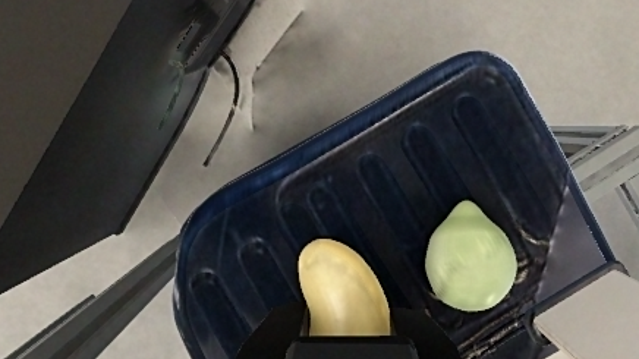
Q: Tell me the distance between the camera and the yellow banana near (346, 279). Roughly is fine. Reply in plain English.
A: 0.16m from the camera.
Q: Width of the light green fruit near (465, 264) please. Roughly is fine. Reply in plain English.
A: Around 0.03m, I'd say.
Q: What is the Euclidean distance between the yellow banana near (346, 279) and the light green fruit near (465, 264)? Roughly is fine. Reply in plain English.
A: Around 0.05m.
